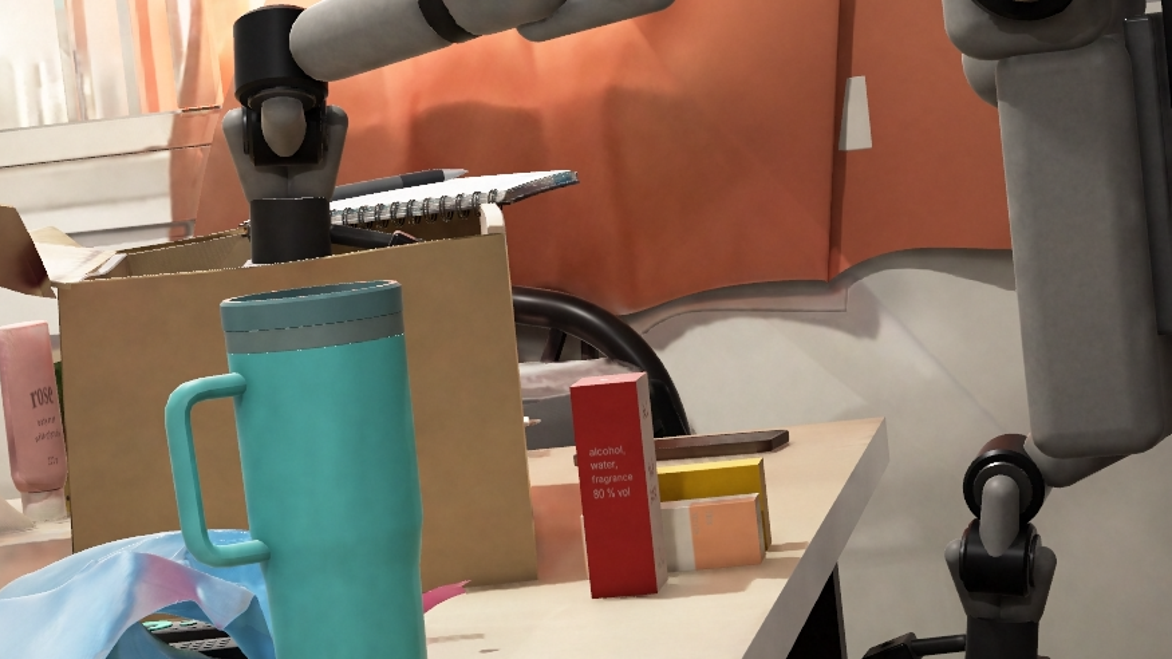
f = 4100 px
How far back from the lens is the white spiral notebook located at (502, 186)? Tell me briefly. 3.06 m.
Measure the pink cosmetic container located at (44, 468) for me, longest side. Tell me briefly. Somewhere around 0.14 m.
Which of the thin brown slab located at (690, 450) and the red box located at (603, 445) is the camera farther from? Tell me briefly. It would be the thin brown slab.
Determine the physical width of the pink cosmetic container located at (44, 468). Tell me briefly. Probably around 0.05 m.
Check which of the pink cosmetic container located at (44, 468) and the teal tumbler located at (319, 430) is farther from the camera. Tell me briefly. I think the pink cosmetic container.
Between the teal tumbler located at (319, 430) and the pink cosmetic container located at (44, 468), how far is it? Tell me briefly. Around 1.37 m.
